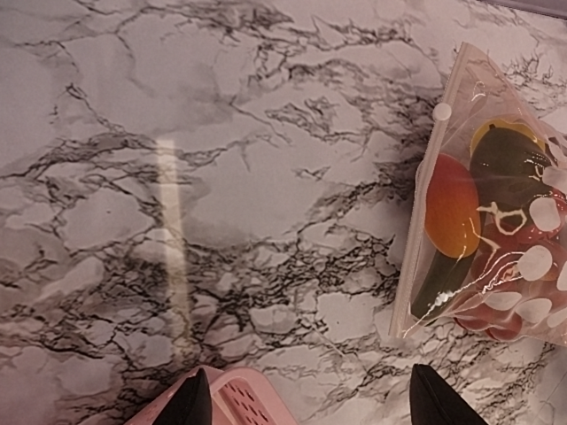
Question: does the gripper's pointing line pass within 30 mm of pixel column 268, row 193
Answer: No

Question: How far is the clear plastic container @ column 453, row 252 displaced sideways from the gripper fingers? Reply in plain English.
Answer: Looks like 126 mm right.

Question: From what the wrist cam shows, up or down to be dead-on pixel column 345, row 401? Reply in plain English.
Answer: Move the hand down.

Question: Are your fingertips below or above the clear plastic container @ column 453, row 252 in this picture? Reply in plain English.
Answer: In the picture, the fingertips are below the clear plastic container @ column 453, row 252.

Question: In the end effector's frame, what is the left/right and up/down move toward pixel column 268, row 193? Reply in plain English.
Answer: It's 16 mm left and 70 mm down in the gripper's frame.

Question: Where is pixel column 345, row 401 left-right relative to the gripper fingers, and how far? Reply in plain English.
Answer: Approximately 46 mm right.

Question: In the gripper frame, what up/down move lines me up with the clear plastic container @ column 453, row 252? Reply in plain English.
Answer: It's 98 mm down in the gripper's frame.

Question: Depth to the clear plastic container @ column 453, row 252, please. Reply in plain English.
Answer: That's 311 mm.

